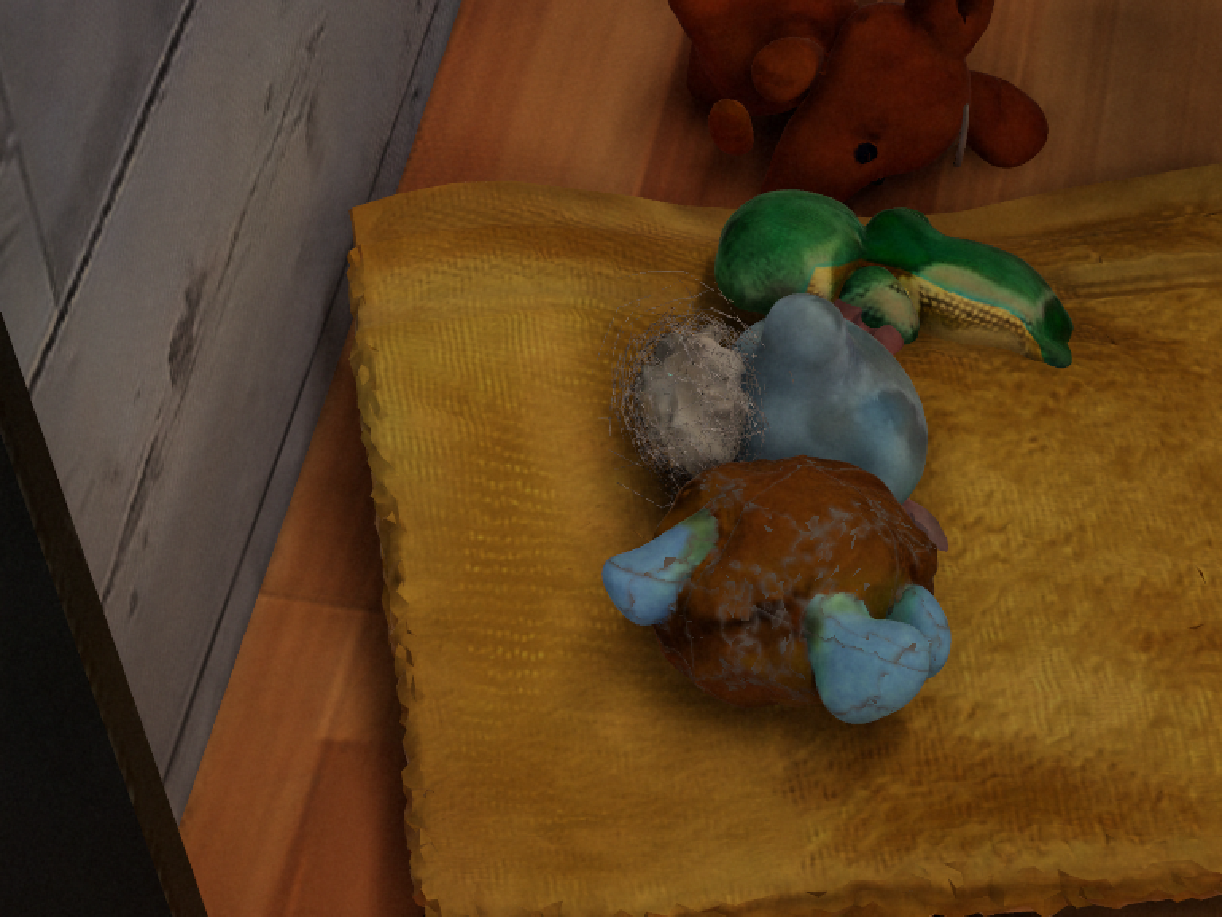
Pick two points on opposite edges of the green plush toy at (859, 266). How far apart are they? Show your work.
Real span ≈ 6.6 cm
Edge pixels: (719, 239), (1064, 307)
Span in pixels = √((1064 − 719)² + (307 − 239)²) = 352 px
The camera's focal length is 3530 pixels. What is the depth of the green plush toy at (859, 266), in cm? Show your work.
Depth = focal length × real span ÷ span in pixels = 3530 × 6.6 ÷ 352 = 66.2 cm
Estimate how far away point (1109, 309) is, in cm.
67.5
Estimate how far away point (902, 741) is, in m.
0.606
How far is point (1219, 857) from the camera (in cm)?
58.5
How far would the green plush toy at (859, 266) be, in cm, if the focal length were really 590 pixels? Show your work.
Depth = focal length × real span ÷ span in pixels = 590 × 6.6 ÷ 352 = 11.1 cm
